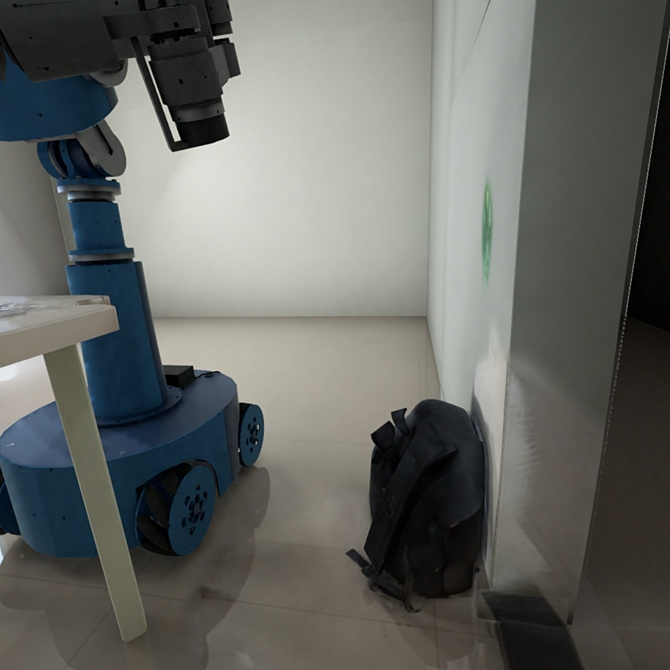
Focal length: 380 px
Looking at this photo, what's the depth of point x=440, y=341 (centimeters)? -> About 178.7 cm
Range to the black backpack seen at x=417, y=507 (centimeters)? -> About 75.8 cm
Estimate depth: point x=412, y=456. (Unit: centimeters) -> About 78.7 cm
